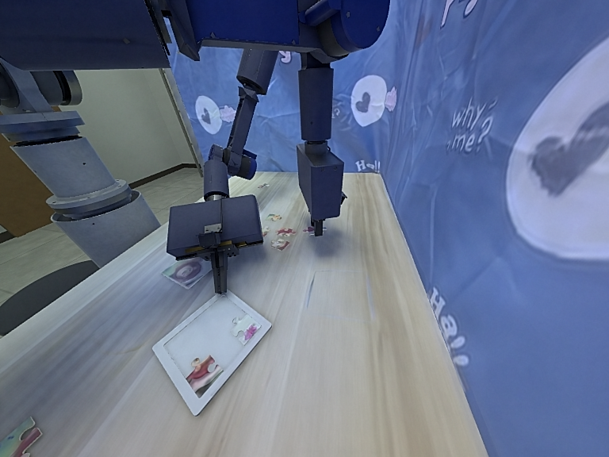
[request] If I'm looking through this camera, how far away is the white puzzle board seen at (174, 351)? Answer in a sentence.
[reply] Relative to the camera, the white puzzle board seen at (174, 351) sits at a depth of 23.2 centimeters.
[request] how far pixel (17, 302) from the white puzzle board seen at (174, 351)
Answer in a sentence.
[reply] The distance from pixel (17, 302) to the white puzzle board seen at (174, 351) is 95.0 centimeters.
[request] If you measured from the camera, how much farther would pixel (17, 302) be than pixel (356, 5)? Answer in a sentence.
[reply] The front-to-back separation from pixel (356, 5) back to pixel (17, 302) is 49.5 centimeters.
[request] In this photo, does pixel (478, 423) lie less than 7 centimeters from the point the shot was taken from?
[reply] no
